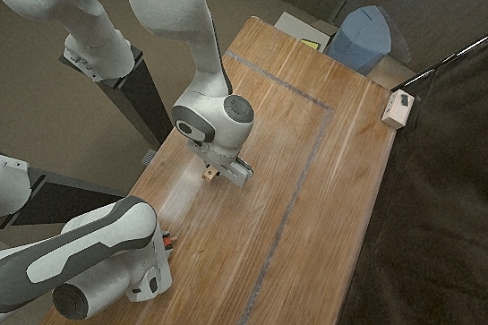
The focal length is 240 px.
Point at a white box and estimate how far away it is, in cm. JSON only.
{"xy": [399, 101], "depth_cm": 91.8}
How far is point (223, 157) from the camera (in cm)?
57.2
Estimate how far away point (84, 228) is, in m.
0.35
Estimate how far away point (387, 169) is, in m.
0.92
